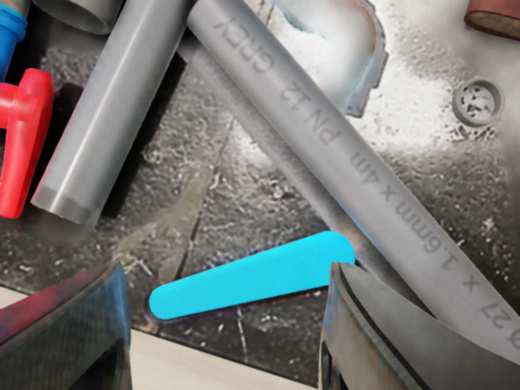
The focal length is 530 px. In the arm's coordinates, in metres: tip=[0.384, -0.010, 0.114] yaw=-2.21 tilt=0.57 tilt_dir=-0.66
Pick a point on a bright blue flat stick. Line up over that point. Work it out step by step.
Bright blue flat stick: at (279, 271)
Going straight down, the gripper lands at: (242, 273)
Gap right in the picture ≈ 0.016 m
Gap up in the picture ≈ 0.000 m
Picture right, in the arm's axes = (cos(yaw), sin(yaw)) = (cos(-2.21), sin(-2.21)) = (-0.597, -0.803)
Picture up, in the arm's axes = (-sin(yaw), cos(yaw)) = (0.803, -0.597)
Move = gap right × picture right + gap up × picture up = 0.016 × (-0.597, -0.803) + 0.000 × (0.803, -0.597) = (-0.010, -0.013) m
Target = tip + move = (0.384, -0.010) + (-0.010, -0.013) = (0.374, -0.023) m
Distance to move = √((-0.010)² + (-0.013)²) = 0.016 m
Lined up to begin with (within 0.02 m)? 0.016 < 0.02, so yes
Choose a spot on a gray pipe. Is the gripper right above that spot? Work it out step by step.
Gray pipe: at (104, 128)
Going straight down, the gripper lands at: (242, 273)
Gap right in the picture ≈ -0.055 m
Gap up in the picture ≈ 0.057 m
Picture right, in the arm's axes = (cos(yaw), sin(yaw)) = (cos(-2.21), sin(-2.21)) = (-0.597, -0.803)
Picture up, in the arm's axes = (-sin(yaw), cos(yaw)) = (0.803, -0.597)
Move = gap right × picture right + gap up × picture up = -0.055 × (-0.597, -0.803) + 0.057 × (0.803, -0.597) = (0.079, 0.010) m
Target = tip + move = (0.384, -0.010) + (0.079, 0.010) = (0.463, 0.000) m
Distance to move = √(0.079² + 0.010²) = 0.080 m
Lined up (within 0.02 m)? 0.080 ≥ 0.02, so no
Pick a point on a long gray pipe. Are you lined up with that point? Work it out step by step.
Long gray pipe: at (270, 63)
Going straight down, the gripper lands at: (242, 273)
Gap right in the picture ≈ 0.012 m
Gap up in the picture ≈ 0.085 m
Picture right, in the arm's axes = (cos(yaw), sin(yaw)) = (cos(-2.21), sin(-2.21)) = (-0.597, -0.803)
Picture up, in the arm's axes = (-sin(yaw), cos(yaw)) = (0.803, -0.597)
Move = gap right × picture right + gap up × picture up = 0.012 × (-0.597, -0.803) + 0.085 × (0.803, -0.597) = (0.061, -0.060) m
Target = tip + move = (0.384, -0.010) + (0.061, -0.060) = (0.445, -0.070) m
Distance to move = √(0.061² + (-0.060)²) = 0.086 m
Lined up (within 0.02 m)? 0.086 ≥ 0.02, so no
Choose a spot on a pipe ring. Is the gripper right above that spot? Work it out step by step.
Pipe ring: at (501, 101)
Going straight down, the gripper lands at: (242, 273)
Gap right in the picture ≈ 0.115 m
Gap up in the picture ≈ 0.075 m
Picture right, in the arm's axes = (cos(yaw), sin(yaw)) = (cos(-2.21), sin(-2.21)) = (-0.597, -0.803)
Picture up, in the arm's axes = (-sin(yaw), cos(yaw)) = (0.803, -0.597)
Move = gap right × picture right + gap up × picture up = 0.115 × (-0.597, -0.803) + 0.075 × (0.803, -0.597) = (-0.008, -0.137) m
Target = tip + move = (0.384, -0.010) + (-0.008, -0.137) = (0.376, -0.147) m
Distance to move = √((-0.008)² + (-0.137)²) = 0.137 m
Lined up (within 0.02 m)? 0.137 ≥ 0.02, so no
